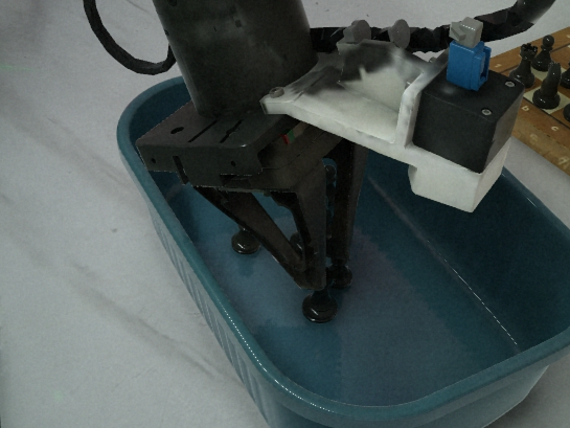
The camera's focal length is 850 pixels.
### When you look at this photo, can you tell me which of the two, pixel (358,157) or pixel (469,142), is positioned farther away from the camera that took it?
Pixel (358,157), it's more distant.

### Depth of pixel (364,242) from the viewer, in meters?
Somewhere near 0.472 m.

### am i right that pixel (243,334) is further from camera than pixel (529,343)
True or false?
False.

